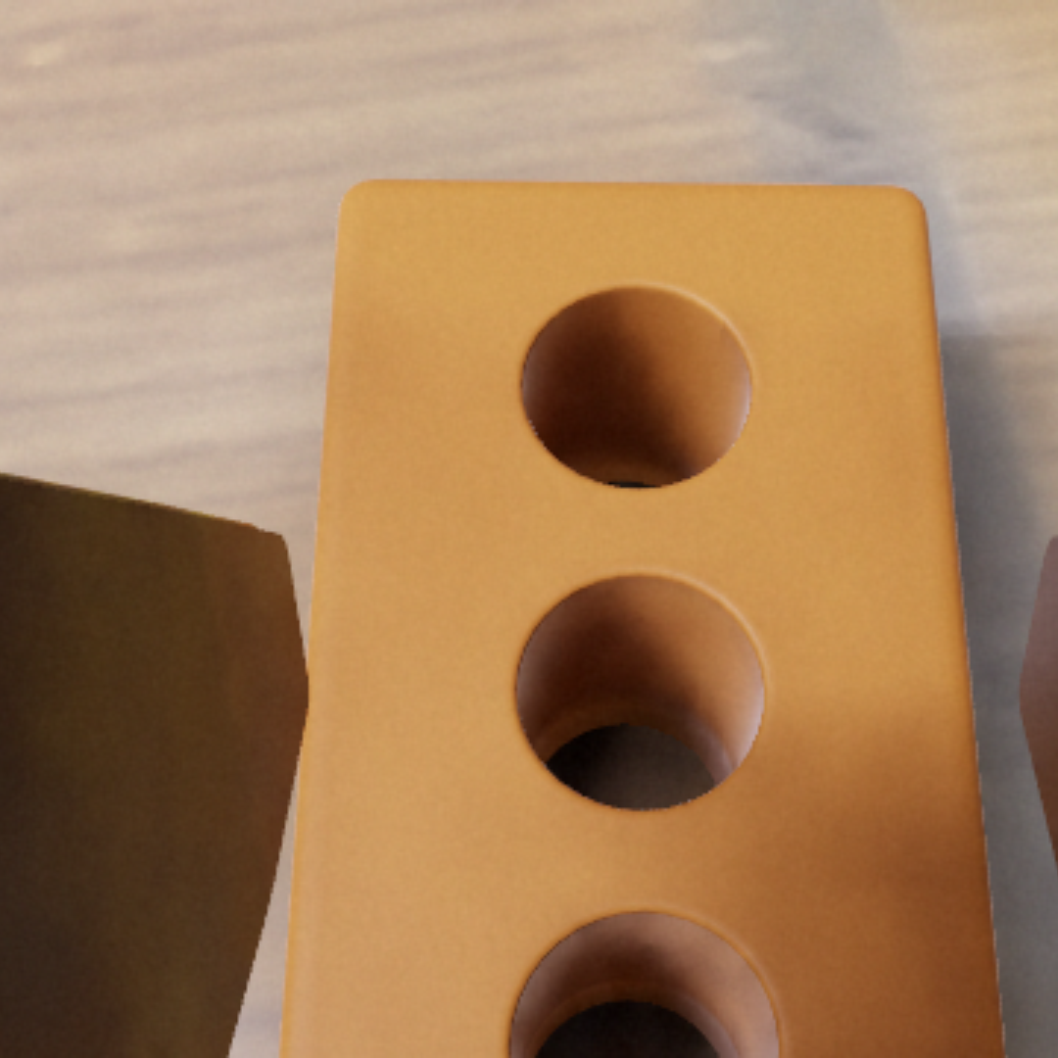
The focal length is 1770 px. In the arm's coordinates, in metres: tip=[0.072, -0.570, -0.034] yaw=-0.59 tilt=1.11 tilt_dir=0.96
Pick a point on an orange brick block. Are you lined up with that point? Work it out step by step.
Orange brick block: pixel (700, 315)
Where the gripper would land if lowered straight down: (630, 844)
Gap right in the picture ≈ 0.007 m
Gap up in the picture ≈ 0.049 m
Picture right, in the arm's axes = (cos(yaw), sin(yaw)) = (cos(-0.59), sin(-0.59)) = (0.831, -0.556)
Picture up, in the arm's axes = (-sin(yaw), cos(yaw)) = (0.556, 0.831)
Move = gap right · picture right + gap up · picture up = 0.007 · (0.831, -0.556) + 0.049 · (0.556, 0.831) = (0.033, 0.037) m
New position = tip + move = (0.072, -0.570) + (0.033, 0.037) = (0.105, -0.533) m
Distance to move = √(0.033² + 0.037²) = 0.050 m
Lined up (within 0.02 m)? 0.050 ≥ 0.02, so no
